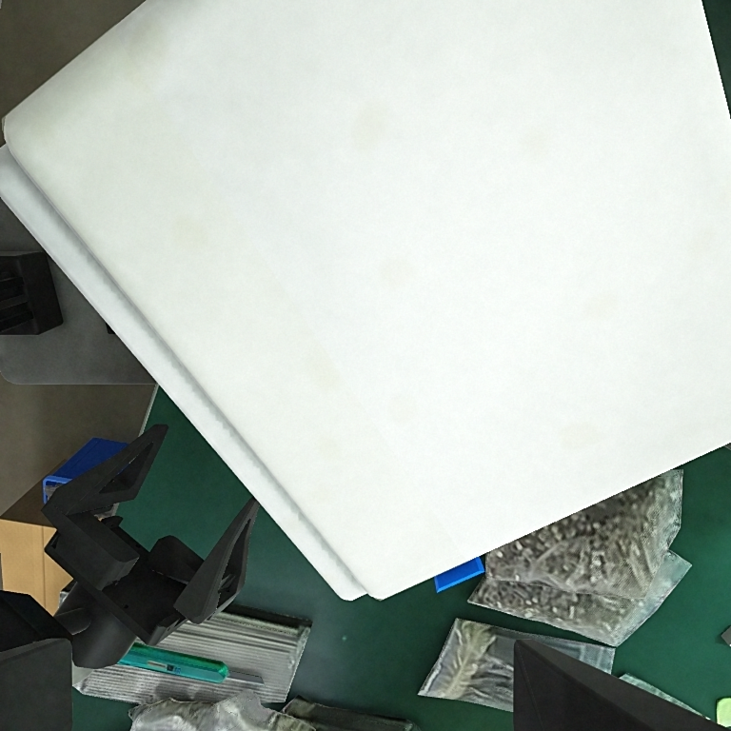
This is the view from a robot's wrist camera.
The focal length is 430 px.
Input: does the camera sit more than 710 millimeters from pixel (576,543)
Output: No
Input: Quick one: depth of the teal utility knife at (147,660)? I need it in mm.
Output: 525 millimeters
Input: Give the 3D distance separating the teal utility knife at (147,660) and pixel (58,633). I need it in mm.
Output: 380 millimeters
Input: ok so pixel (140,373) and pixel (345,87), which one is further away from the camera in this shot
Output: Pixel (140,373)
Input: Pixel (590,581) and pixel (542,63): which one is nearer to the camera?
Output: Pixel (542,63)
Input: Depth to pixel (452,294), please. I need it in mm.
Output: 117 millimeters
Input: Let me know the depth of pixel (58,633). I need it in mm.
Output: 229 millimeters
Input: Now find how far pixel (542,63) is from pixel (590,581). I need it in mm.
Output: 516 millimeters
